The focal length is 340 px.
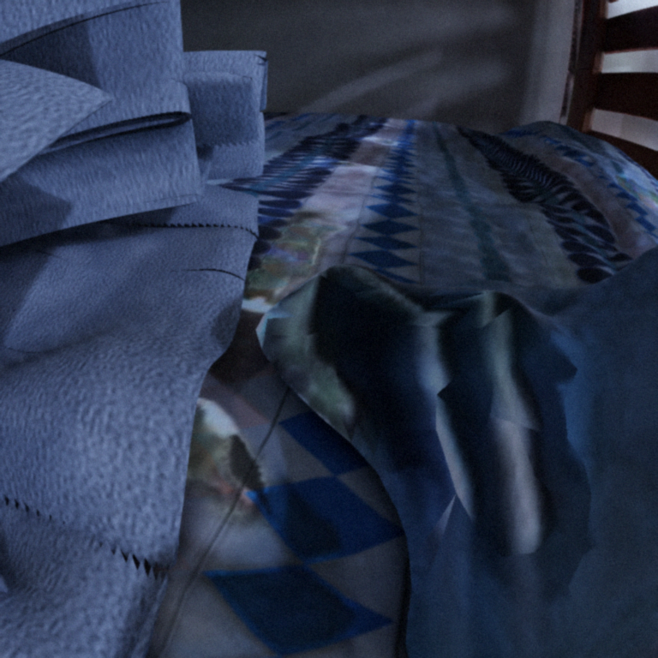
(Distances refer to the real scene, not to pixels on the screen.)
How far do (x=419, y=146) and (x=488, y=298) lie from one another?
56.8 cm

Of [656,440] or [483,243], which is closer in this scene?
[656,440]

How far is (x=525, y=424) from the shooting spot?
5.6 centimetres

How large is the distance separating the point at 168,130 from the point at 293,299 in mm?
95

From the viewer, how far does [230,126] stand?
142mm

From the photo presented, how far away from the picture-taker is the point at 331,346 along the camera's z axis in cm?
9.0

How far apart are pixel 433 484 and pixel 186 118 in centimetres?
15.7

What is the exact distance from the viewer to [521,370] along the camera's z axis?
0.207ft

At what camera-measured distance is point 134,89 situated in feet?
0.33

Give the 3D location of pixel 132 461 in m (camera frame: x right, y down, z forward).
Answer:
(-0.042, 0.028, 0.060)

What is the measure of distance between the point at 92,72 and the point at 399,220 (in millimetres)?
213

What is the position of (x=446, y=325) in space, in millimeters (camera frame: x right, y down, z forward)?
(29, -1, 79)

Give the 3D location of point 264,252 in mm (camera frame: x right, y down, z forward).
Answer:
(-39, -46, 196)

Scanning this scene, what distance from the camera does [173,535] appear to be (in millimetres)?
59

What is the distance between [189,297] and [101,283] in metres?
0.06

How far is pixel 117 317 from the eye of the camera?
0.12 meters

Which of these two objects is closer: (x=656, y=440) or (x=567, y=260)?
(x=656, y=440)

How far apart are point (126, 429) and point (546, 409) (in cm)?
8.8

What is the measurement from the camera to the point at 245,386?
11.0cm

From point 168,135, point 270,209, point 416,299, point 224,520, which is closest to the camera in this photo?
point 224,520

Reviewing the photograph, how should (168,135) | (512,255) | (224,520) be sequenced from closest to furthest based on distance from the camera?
(224,520) < (168,135) < (512,255)

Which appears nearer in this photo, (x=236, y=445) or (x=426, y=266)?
(x=236, y=445)

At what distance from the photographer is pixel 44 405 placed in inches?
2.32
